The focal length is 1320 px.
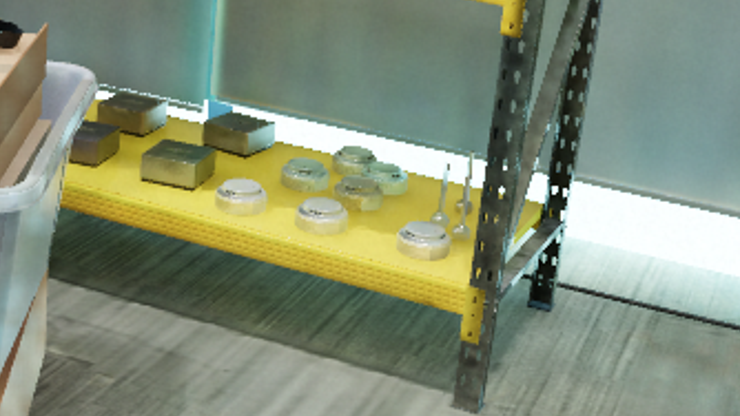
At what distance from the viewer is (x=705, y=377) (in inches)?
99.10

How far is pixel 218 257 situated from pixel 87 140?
1.337ft

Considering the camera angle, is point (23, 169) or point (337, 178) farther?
point (337, 178)

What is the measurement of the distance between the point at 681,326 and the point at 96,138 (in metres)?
1.232

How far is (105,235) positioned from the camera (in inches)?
111.40

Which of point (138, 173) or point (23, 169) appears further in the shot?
point (138, 173)

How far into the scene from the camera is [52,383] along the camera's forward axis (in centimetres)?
223.2

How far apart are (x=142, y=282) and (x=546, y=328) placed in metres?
0.805

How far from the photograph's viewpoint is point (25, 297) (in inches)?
77.27

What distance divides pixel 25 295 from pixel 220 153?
0.829 metres

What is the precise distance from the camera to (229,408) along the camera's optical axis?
7.289 feet

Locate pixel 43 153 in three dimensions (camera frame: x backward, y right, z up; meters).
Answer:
(-1.760, -0.436, 0.072)

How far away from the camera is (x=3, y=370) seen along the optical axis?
6.179 ft

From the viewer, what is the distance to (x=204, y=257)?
2.778m

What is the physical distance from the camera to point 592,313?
273.0 centimetres

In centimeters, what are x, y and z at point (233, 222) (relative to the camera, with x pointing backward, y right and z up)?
(-238.0, -24.5, -2.6)

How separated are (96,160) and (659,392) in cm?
114.4

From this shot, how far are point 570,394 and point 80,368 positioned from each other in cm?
86.5

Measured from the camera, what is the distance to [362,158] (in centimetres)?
267.8

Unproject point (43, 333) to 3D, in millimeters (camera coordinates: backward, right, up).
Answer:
(-2273, -560, -214)
